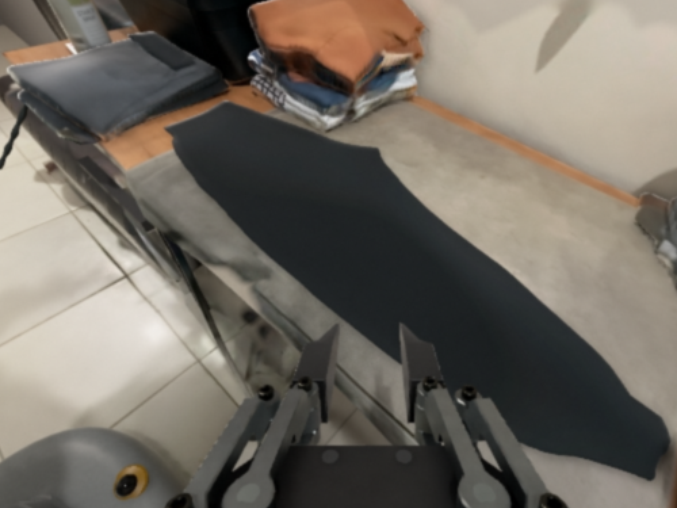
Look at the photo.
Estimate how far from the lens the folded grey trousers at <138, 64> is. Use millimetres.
533mm.
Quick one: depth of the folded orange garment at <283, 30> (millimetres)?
462mm.
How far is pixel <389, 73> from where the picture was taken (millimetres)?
526mm.
